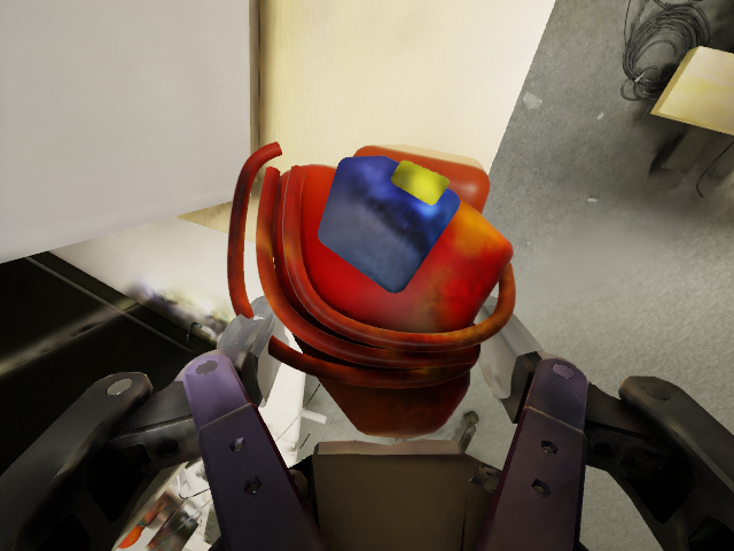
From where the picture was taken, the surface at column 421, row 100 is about 0.197 m away.
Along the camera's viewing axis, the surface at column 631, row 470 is 0.073 m out.
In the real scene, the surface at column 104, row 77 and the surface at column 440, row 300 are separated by 0.144 m, point to point.
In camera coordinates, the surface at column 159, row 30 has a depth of 0.121 m.
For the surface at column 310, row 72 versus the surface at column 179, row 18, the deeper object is the surface at column 310, row 72.
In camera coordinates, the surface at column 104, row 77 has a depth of 0.107 m.
